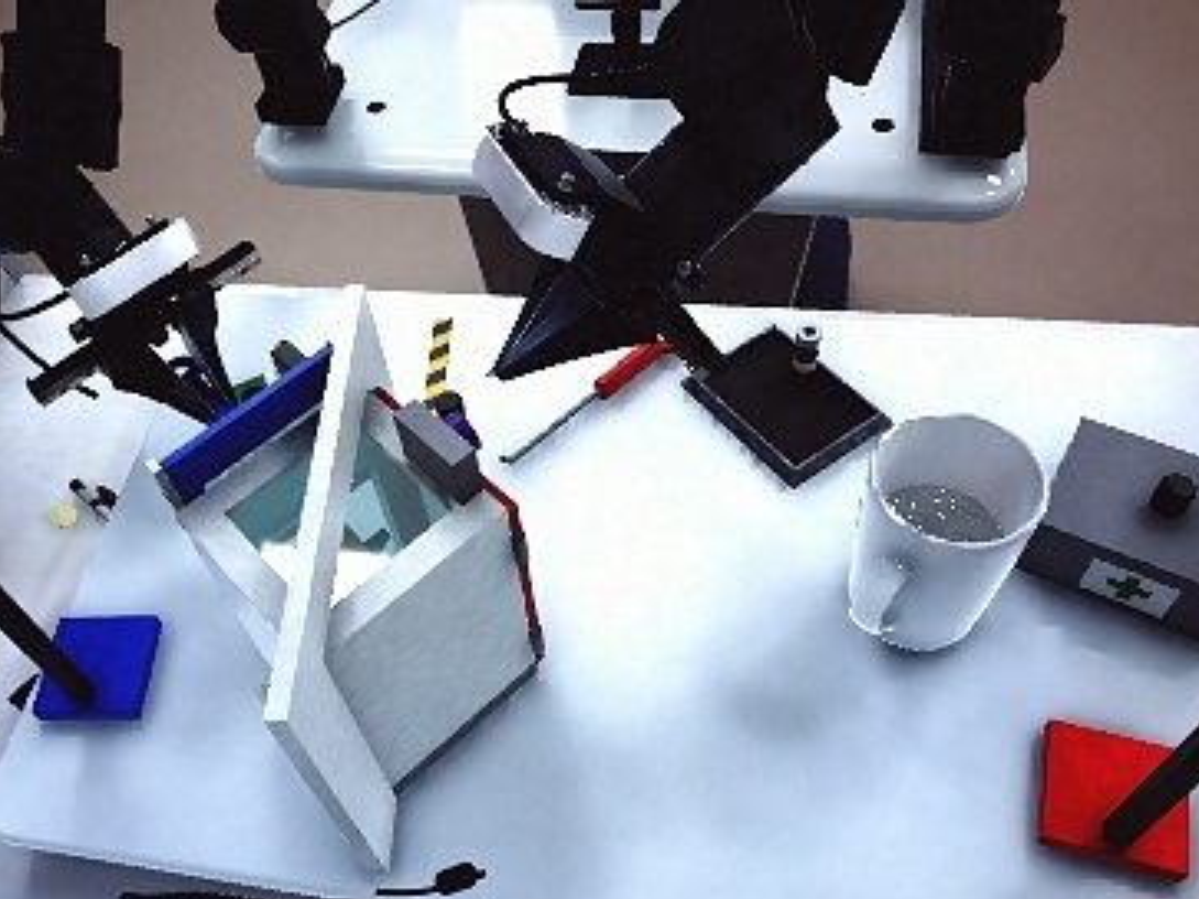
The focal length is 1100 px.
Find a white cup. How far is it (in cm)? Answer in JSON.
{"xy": [926, 523], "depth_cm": 60.6}
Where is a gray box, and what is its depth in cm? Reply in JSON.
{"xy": [1127, 510], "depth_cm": 60.8}
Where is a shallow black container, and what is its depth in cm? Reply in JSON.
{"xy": [787, 414], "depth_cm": 73.0}
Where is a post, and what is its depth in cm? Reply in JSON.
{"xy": [1134, 801], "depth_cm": 51.1}
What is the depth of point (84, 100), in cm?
69.7
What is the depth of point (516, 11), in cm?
113.6
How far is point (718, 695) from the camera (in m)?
0.630
